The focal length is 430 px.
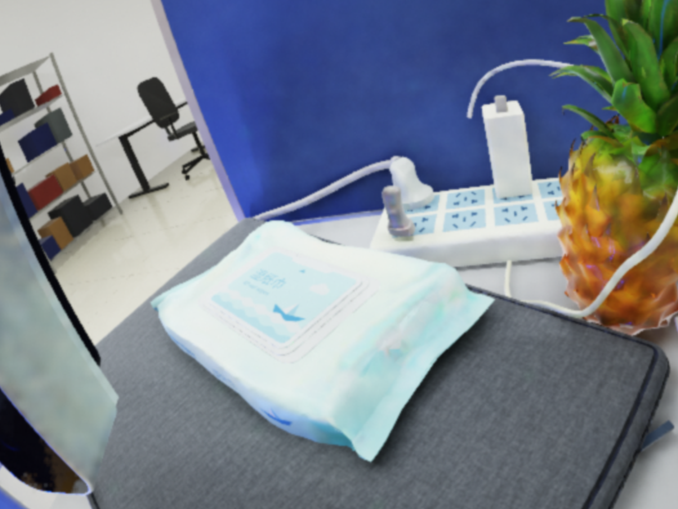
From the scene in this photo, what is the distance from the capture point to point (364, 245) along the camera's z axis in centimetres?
40.8

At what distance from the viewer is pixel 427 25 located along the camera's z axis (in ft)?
1.076

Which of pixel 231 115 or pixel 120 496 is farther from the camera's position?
pixel 231 115

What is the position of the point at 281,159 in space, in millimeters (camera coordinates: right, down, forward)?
(-63, -102, 452)

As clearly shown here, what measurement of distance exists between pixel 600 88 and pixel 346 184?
29.5 centimetres

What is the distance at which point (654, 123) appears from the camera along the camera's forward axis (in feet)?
0.511

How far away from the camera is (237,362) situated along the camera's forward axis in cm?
22.2

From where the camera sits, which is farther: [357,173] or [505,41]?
[357,173]

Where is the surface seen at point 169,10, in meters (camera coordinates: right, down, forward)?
(-0.187, -0.258, 0.385)

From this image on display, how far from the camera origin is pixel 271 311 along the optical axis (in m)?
0.252

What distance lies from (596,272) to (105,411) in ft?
0.731

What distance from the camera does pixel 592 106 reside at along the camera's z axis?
12.48 inches

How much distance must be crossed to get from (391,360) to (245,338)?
0.087 metres

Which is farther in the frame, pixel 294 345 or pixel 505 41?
pixel 505 41

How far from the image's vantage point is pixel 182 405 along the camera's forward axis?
25.3cm

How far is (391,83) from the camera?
0.369 metres

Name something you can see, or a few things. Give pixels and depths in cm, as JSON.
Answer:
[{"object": "pineapple", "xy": [597, 232], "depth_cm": 18.9}, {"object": "white plug", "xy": [400, 177], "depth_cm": 36.5}, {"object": "white power adapter", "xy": [507, 132], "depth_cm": 30.5}]

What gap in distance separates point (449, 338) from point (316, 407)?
0.252 ft
